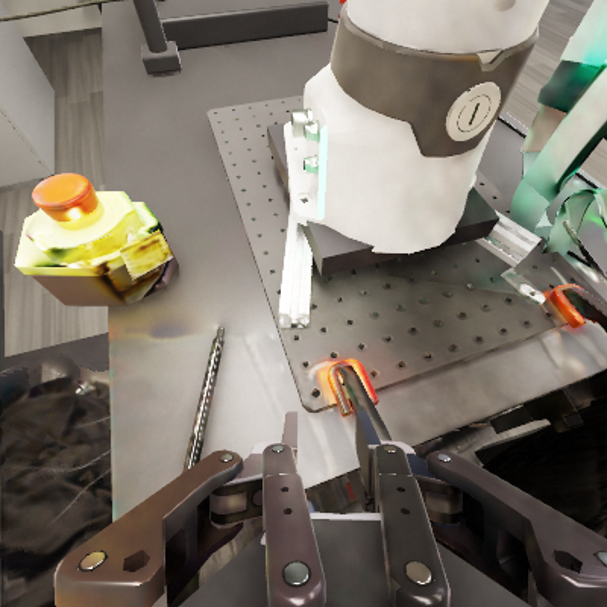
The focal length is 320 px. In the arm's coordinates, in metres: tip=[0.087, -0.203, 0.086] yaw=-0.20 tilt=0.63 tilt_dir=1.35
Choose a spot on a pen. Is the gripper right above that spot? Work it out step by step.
Pen: pixel (211, 372)
Going straight down, the gripper lands at: (318, 454)
Offset right in the image ≈ -0.087 m
Offset up in the image ≈ 0.060 m
Image right, in the arm's axes = (cos(yaw), sin(yaw)) = (cos(-0.20), sin(-0.20)) = (0.980, -0.199)
Image up, in the arm's axes = (-sin(yaw), cos(yaw)) = (0.199, 0.980)
Move = offset right · image right + offset up · image up = -0.087 · (0.980, -0.199) + 0.060 · (0.199, 0.980) = (-0.073, 0.076) m
Target = tip + move = (0.087, -0.203) + (-0.073, 0.076) = (0.014, -0.127) m
Length of the move = √((-0.073)² + 0.076²) = 0.105 m
Lined up (within 0.02 m)? 0.105 ≥ 0.02, so no
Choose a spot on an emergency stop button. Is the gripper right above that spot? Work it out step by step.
Emergency stop button: pixel (64, 246)
Going straight down, the gripper lands at: (318, 454)
Offset right in the image ≈ -0.196 m
Offset up in the image ≈ 0.137 m
Image right, in the arm's axes = (cos(yaw), sin(yaw)) = (cos(-0.20), sin(-0.20)) = (0.980, -0.199)
Image up, in the arm's axes = (-sin(yaw), cos(yaw)) = (0.199, 0.980)
Move = offset right · image right + offset up · image up = -0.196 · (0.980, -0.199) + 0.137 · (0.199, 0.980) = (-0.165, 0.173) m
Target = tip + move = (0.087, -0.203) + (-0.165, 0.173) = (-0.078, -0.030) m
Length of the move = √((-0.165)² + 0.173²) = 0.239 m
Lined up (within 0.02 m)? 0.239 ≥ 0.02, so no
